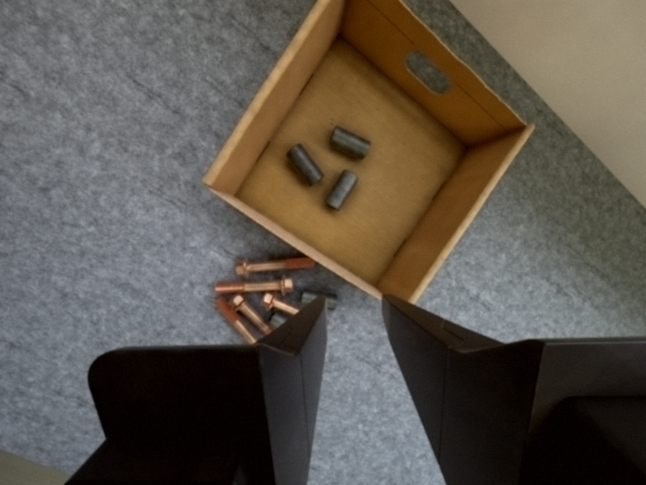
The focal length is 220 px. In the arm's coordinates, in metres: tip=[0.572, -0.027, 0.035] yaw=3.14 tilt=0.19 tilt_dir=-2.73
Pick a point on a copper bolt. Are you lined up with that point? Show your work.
Copper bolt: at (246, 265)
Where the gripper would land: (321, 256)
Gap right in the image ≈ -0.073 m
Gap up in the image ≈ 0.000 m
Image right, in the arm's axes = (cos(yaw), sin(yaw)) = (cos(3.14), sin(3.14)) = (-1.000, 0.002)
Image up, in the arm's axes = (-sin(yaw), cos(yaw)) = (-0.002, -1.000)
Move = gap right × image right + gap up × image up = -0.073 × (-1.000, 0.002) + 0.000 × (-0.002, -1.000) = (0.073, 0.000) m
Target = tip + move = (0.572, -0.027) + (0.073, 0.000) = (0.645, -0.027) m
Length of the move = √(0.073² + 0.000²) = 0.073 m
Lined up (within 0.02 m)? 0.073 ≥ 0.02, so no
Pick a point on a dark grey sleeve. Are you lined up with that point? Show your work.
Dark grey sleeve: at (339, 188)
Where the gripper would land: (321, 256)
Gap right in the image ≈ 0.017 m
Gap up in the image ≈ 0.066 m
Image right, in the arm's axes = (cos(yaw), sin(yaw)) = (cos(3.14), sin(3.14)) = (-1.000, 0.002)
Image up, in the arm's axes = (-sin(yaw), cos(yaw)) = (-0.002, -1.000)
Move = gap right × image right + gap up × image up = 0.017 × (-1.000, 0.002) + 0.066 × (-0.002, -1.000) = (-0.017, -0.066) m
Target = tip + move = (0.572, -0.027) + (-0.017, -0.066) = (0.555, -0.093) m
Length of the move = √((-0.017)² + (-0.066)²) = 0.068 m
Lined up (within 0.02 m)? 0.068 ≥ 0.02, so no
